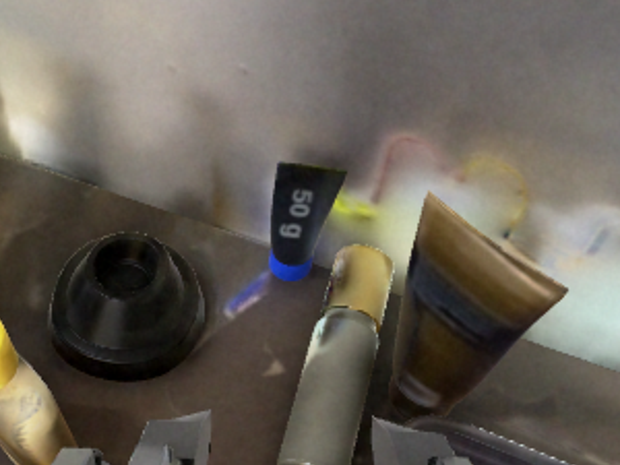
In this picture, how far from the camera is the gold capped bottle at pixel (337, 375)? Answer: 15.8 inches
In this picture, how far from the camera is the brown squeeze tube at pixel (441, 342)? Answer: 14.2 inches
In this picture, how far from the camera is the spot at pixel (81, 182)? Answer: 19.0 inches
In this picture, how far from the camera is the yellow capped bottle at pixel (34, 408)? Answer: 12.5 inches
